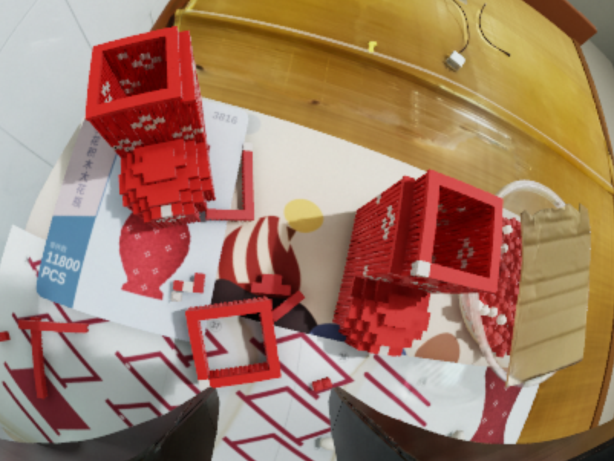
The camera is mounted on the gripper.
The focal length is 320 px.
quick one: wrist camera frame, up or down for the fingers to point at the red toy brick model at (164, 132)
Up.

quick one: wrist camera frame, up or down for the fingers to point at the point at (483, 392)
Down.

quick one: wrist camera frame, up or down for the fingers to point at the point at (253, 435)
Down.

Which is nearer to the fingertips of the gripper, the red square brick ring at (264, 304) or the point at (578, 239)?
The red square brick ring at (264, 304).

Which way is the point at (253, 435) from the gripper, left or right?
Left.

How far left or right of the fingertips is the red toy brick model at (164, 132)? Roughly is fine.
Left: 3 in.

How far is the point at (483, 392) laterally from where the fingertips are? Roughly is fine.
Right: 8 in.

